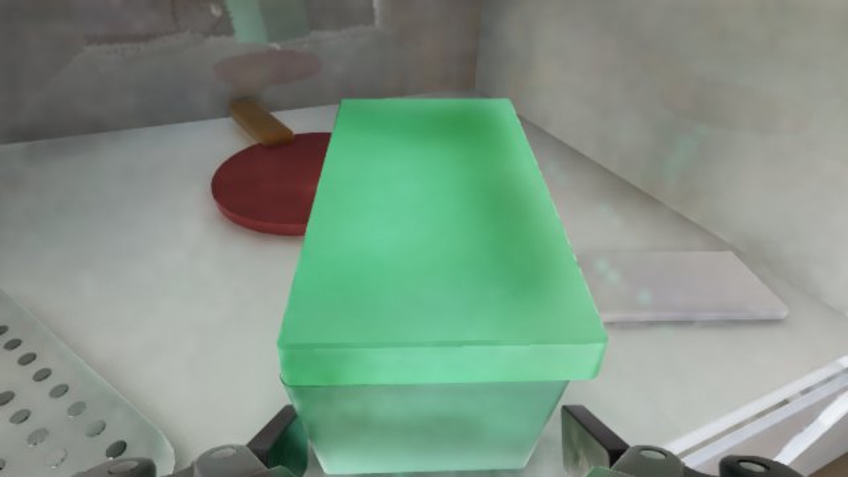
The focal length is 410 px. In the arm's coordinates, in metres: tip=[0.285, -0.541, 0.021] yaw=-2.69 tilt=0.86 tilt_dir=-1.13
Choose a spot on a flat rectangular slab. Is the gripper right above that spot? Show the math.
Flat rectangular slab: pixel (687, 274)
Where the gripper would land: (432, 442)
Gap right in the image ~ 0.146 m
Gap up in the image ~ 0.093 m
Image right, in the arm's axes = (cos(yaw), sin(yaw)) = (cos(-2.69), sin(-2.69)) = (-0.900, -0.436)
Image up, in the arm's axes = (-sin(yaw), cos(yaw)) = (0.436, -0.900)
Move = gap right * image right + gap up * image up = 0.146 * (-0.900, -0.436) + 0.093 * (0.436, -0.900) = (-0.091, -0.147) m
Target = tip + move = (0.285, -0.541) + (-0.091, -0.147) = (0.194, -0.688) m
Distance to move = sqrt((-0.091)**2 + (-0.147)**2) = 0.173 m
Lined up (within 0.02 m)? 0.173 >= 0.02, so no
